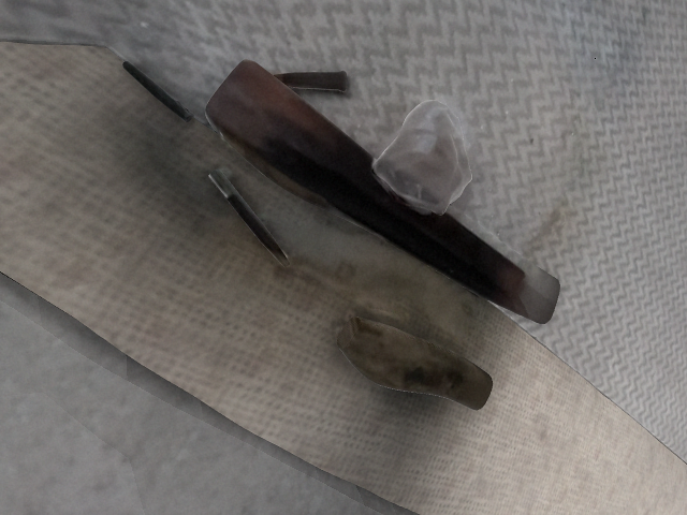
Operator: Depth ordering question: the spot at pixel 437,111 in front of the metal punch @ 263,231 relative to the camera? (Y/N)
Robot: N
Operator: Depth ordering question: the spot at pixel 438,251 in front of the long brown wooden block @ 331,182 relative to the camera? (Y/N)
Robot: N
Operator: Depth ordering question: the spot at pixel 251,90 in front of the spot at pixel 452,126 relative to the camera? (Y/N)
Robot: Y
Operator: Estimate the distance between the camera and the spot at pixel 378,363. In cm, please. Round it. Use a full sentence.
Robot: The distance between the camera and the spot at pixel 378,363 comes out to 16 cm.
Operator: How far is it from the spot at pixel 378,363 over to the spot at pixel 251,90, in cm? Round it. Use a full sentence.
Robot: The real-world distance between the spot at pixel 378,363 and the spot at pixel 251,90 is approximately 19 cm.
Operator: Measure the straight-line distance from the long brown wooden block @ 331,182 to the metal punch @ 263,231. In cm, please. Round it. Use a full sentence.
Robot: The straight-line distance between the long brown wooden block @ 331,182 and the metal punch @ 263,231 is 6 cm.
